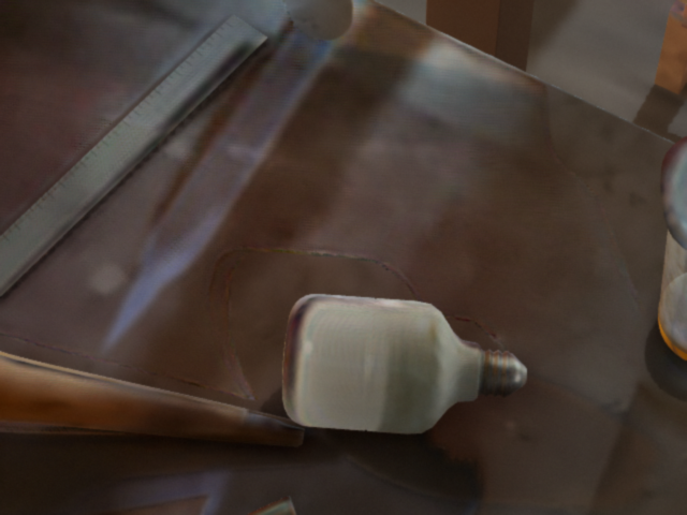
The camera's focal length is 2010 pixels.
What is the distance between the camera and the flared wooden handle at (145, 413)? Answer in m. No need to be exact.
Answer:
1.1 m
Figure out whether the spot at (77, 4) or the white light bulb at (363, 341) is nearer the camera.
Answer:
the white light bulb at (363, 341)
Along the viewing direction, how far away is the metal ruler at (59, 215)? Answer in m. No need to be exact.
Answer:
1.2 m
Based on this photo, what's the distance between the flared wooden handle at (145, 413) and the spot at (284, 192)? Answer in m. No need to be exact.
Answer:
0.2 m
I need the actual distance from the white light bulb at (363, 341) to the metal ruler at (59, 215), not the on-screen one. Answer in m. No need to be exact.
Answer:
0.2 m
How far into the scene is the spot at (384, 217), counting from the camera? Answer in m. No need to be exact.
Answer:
1.2 m
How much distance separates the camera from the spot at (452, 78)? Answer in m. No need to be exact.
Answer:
1.3 m
